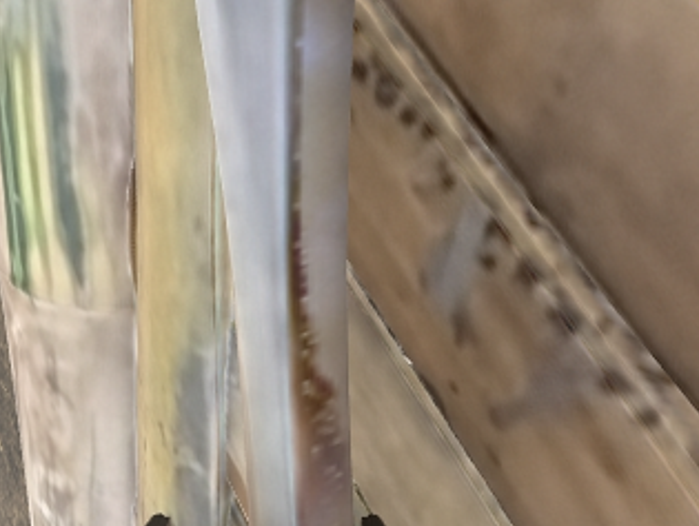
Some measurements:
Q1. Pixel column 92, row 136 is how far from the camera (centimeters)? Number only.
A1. 23.6

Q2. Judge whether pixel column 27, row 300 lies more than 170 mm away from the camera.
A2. yep

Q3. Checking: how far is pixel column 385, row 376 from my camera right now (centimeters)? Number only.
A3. 18.4

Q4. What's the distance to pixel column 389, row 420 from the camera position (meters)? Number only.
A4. 0.185

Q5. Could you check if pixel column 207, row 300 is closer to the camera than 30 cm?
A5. yep

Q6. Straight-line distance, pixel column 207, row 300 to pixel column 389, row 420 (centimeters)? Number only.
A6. 5.7

